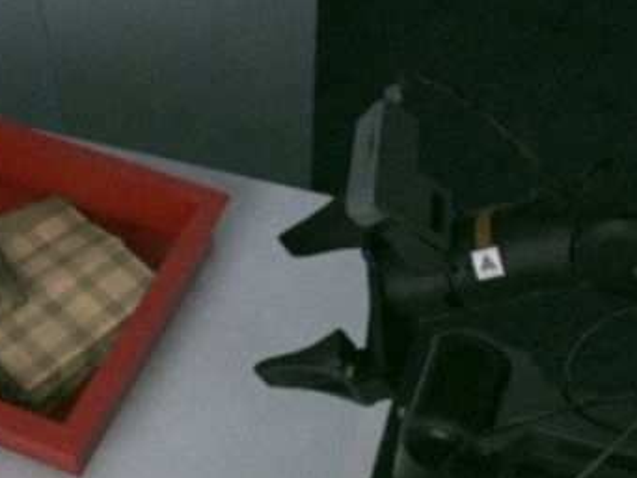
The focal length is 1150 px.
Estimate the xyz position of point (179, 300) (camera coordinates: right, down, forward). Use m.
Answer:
(-0.132, 0.059, 1.096)

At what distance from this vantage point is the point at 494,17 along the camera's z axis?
2.505 meters

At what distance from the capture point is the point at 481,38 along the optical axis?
8.079 feet

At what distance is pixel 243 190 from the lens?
47.12 inches

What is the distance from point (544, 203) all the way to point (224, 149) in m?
1.186

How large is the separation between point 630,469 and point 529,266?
0.228 metres

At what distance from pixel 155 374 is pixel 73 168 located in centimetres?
22.4

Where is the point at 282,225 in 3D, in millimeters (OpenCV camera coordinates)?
(-37, -13, 1169)

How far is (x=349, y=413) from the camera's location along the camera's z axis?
3.402 ft

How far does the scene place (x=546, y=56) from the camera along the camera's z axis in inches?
95.74

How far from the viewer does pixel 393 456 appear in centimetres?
95.2

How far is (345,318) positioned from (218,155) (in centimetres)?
76.4

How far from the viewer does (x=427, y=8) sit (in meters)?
2.518

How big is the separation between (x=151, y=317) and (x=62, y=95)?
631mm

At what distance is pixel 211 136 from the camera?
1.771 m

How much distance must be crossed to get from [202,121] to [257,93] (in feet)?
0.321

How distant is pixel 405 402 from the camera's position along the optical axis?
6.248 ft

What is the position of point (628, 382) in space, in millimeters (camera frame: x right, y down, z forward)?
(525, 243, 1939)
